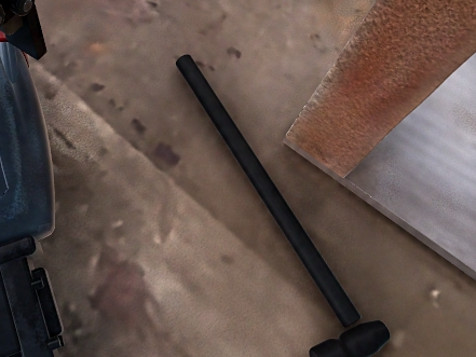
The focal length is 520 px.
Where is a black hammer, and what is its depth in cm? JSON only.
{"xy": [277, 210], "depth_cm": 37.1}
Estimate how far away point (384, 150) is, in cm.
40.6
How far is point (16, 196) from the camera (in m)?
0.32
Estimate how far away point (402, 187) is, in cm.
39.5
